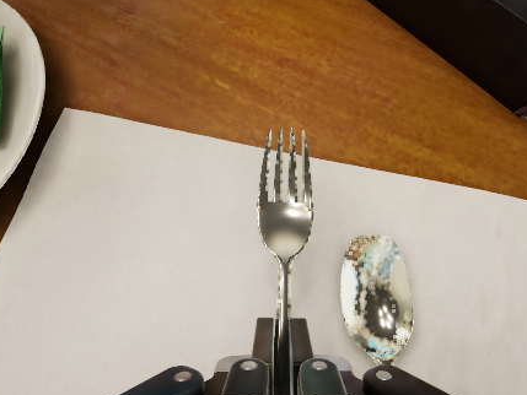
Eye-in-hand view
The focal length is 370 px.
Please report the distance between the lens and the silver spoon. (Unit: m)
Answer: 0.22m
Which side would I find the silver spoon on relative to my fingers, left or right?
Answer: right
